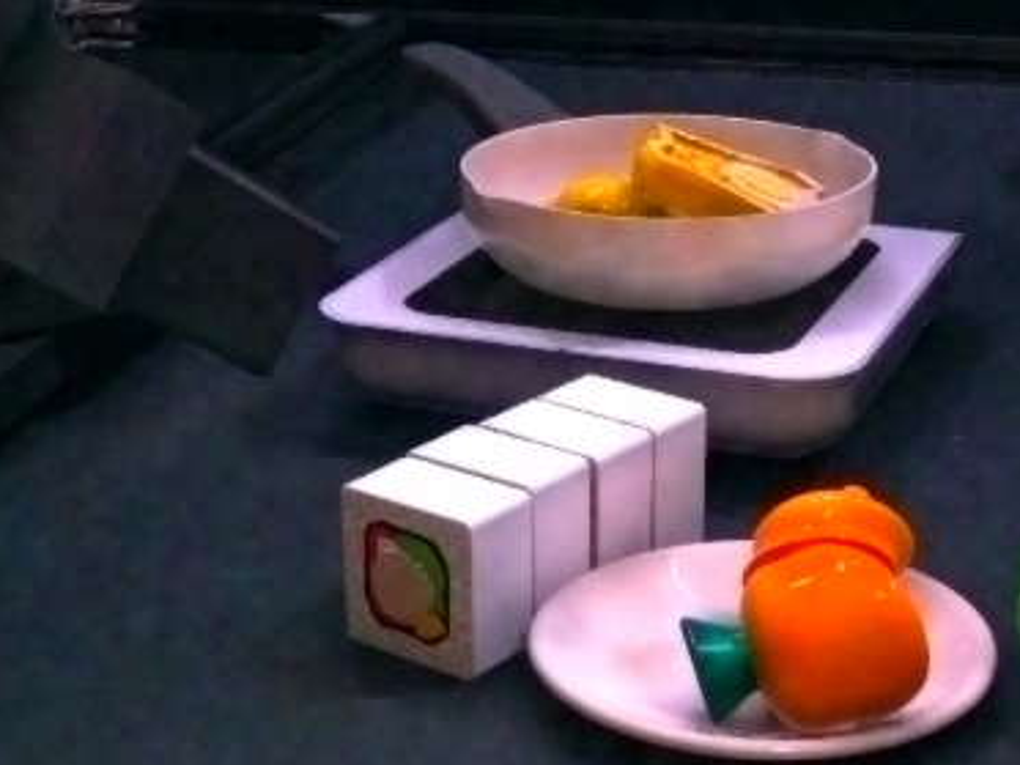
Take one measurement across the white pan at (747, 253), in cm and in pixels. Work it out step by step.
Physical span ≈ 11.8 cm
Opposite edges: (460, 161), (852, 250)
Apparent span = √((852 − 460)² + (250 − 161)²) = 402 px
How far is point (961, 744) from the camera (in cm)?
45.8
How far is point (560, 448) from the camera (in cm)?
50.5
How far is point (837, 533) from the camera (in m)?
0.476
